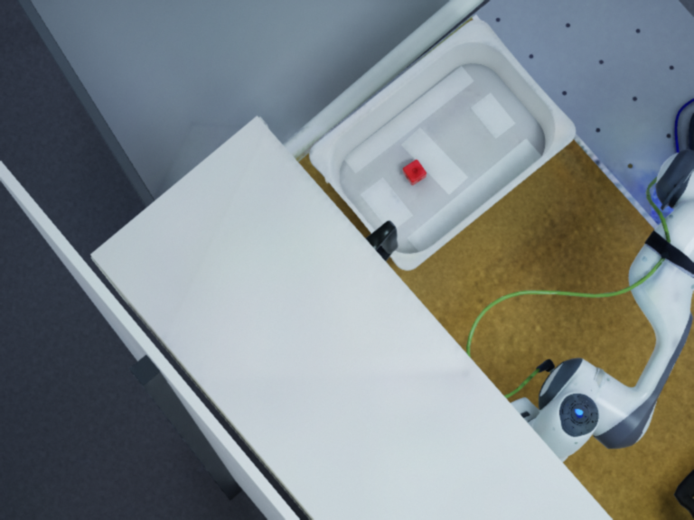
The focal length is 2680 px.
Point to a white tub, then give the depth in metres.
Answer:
(452, 130), 5.004 metres

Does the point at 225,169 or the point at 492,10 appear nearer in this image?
the point at 225,169

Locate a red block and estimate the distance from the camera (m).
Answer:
[414,177], 4.955 m

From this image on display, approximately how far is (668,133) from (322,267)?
1112 millimetres

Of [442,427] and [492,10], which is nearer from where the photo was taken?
[442,427]

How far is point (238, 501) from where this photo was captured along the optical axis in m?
5.892

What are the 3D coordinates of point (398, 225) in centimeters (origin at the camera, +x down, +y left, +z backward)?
(-6.5, -9.5, -497.4)

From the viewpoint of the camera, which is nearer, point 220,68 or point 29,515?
point 220,68

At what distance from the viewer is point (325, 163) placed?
489.9 cm

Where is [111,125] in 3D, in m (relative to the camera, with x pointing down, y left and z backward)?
(-0.263, 0.459, -5.224)

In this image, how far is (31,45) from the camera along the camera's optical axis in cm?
609.0

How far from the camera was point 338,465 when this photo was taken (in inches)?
168.27

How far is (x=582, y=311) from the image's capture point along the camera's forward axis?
4939 mm

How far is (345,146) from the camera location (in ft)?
16.284

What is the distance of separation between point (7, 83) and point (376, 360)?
2032mm

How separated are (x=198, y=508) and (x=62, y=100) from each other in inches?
38.49

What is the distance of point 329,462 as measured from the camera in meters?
4.275

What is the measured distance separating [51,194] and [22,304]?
258 mm

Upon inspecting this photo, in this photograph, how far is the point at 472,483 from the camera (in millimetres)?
4258
